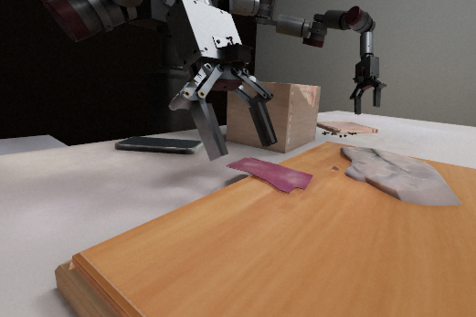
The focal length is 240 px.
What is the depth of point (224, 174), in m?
0.337
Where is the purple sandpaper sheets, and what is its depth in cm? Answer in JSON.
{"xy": [293, 178], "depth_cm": 27.0}
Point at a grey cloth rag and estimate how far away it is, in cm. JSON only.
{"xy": [421, 182], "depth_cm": 25.5}
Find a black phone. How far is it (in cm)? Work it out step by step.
Position in the image: (179, 145)
Edges: (115, 142), (200, 148)
Apparent size = sqrt((200 - 115)^2 + (148 - 142)^2) = 85 px
True size: about 14.5 cm
Depth = focal length * true size / apparent size = 240 * 14.5 / 85 = 40.9 cm
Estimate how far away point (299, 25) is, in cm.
110.1
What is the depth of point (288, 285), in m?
0.127
